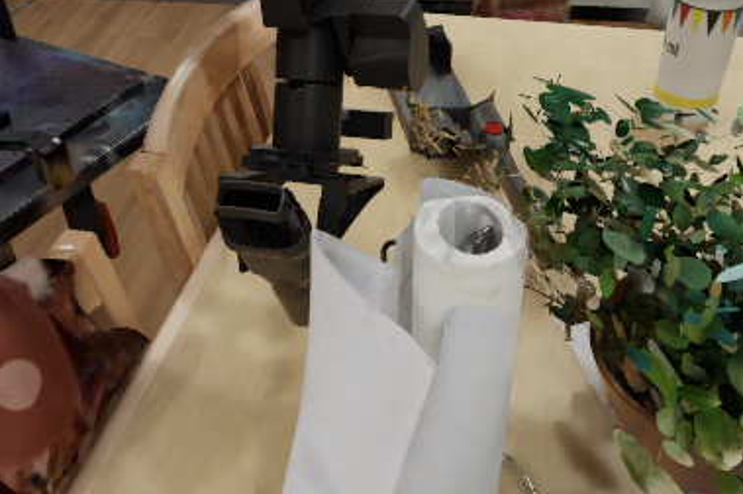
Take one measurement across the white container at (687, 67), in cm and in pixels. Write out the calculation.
Real span ≈ 8.1 cm
Edge pixels: (664, 32), (730, 54)
Span in pixels = √((730 − 664)² + (54 − 32)²) = 70 px
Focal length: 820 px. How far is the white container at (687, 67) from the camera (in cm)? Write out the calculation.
Distance from the camera = focal length × real span ÷ span in pixels = 820 × 8.1 ÷ 70 = 94.9 cm
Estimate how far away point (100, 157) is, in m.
0.887
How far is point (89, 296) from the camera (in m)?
0.724
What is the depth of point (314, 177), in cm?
64.4
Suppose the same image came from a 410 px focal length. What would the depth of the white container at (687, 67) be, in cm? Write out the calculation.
Distance from the camera = focal length × real span ÷ span in pixels = 410 × 8.1 ÷ 70 = 47.4 cm
